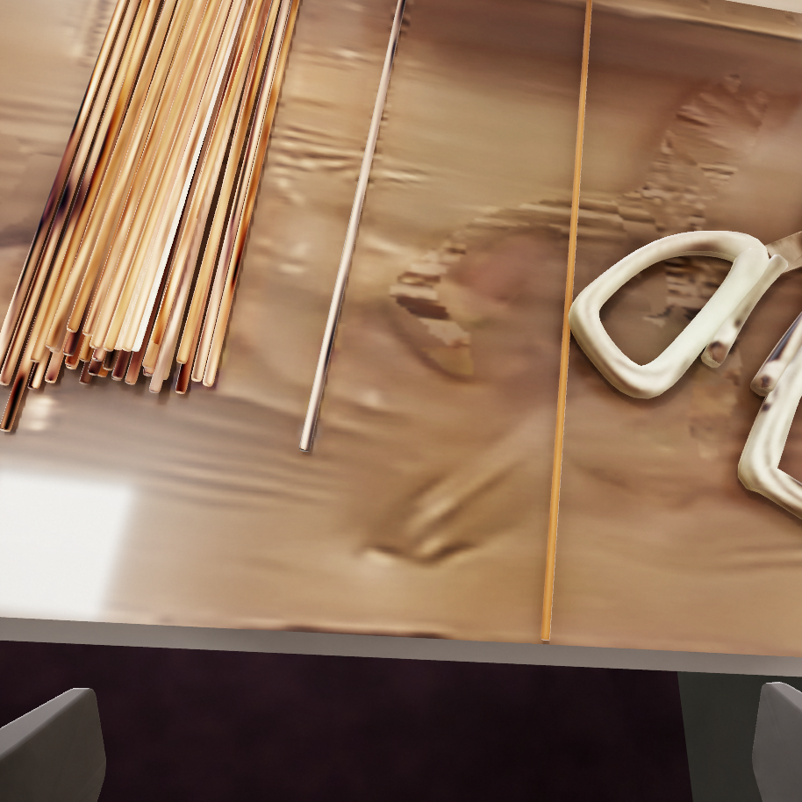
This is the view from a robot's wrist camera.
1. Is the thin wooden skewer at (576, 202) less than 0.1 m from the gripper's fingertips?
No
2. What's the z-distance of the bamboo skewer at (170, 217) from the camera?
About 0.220 m
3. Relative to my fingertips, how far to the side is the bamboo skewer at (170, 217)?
Left: 0.073 m
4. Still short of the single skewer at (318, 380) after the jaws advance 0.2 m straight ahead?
No
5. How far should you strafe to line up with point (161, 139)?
Left: 0.080 m
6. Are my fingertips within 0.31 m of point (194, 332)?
Yes
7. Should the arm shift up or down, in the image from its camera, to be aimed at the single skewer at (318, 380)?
Up
